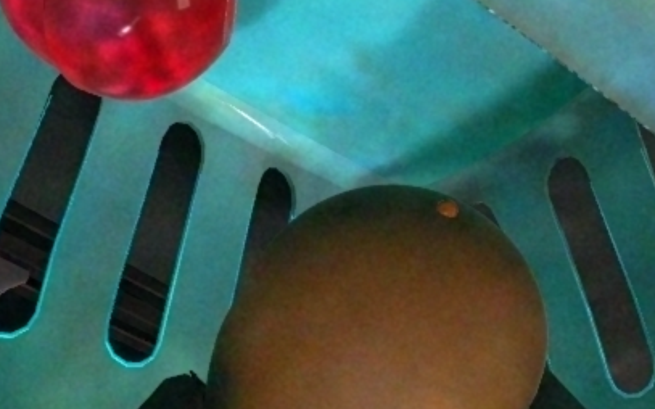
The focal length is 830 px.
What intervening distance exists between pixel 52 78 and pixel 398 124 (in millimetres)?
98

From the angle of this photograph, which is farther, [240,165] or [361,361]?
[240,165]

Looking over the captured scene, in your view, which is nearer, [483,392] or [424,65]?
[483,392]

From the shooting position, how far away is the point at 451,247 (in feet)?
0.349

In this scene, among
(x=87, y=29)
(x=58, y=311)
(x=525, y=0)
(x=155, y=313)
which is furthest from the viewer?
(x=155, y=313)

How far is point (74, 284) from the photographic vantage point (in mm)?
205

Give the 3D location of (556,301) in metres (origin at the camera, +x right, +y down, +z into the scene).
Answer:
(0.066, 0.028, 0.239)

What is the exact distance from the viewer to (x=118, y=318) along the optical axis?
1.015 feet

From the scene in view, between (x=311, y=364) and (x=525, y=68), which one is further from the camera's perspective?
(x=525, y=68)

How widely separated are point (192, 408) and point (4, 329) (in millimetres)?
199

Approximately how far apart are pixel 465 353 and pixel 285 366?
0.022 metres

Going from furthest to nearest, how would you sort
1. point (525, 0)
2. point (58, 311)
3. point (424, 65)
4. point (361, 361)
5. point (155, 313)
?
point (155, 313)
point (424, 65)
point (58, 311)
point (361, 361)
point (525, 0)

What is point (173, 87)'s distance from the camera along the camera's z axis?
176 millimetres

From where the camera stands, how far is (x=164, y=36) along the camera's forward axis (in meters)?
0.159

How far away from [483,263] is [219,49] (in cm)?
8.8

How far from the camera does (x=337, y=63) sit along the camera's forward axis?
0.230m

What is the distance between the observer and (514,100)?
0.241 metres

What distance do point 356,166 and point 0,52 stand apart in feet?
0.360

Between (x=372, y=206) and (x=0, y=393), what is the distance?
0.373 ft

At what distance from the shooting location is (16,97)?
0.675ft

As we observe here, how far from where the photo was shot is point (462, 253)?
0.106m

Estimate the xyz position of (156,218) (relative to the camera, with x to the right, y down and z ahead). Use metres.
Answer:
(-0.059, 0.005, 0.292)

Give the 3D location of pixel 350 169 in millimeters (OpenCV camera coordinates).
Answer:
(7, -11, 266)
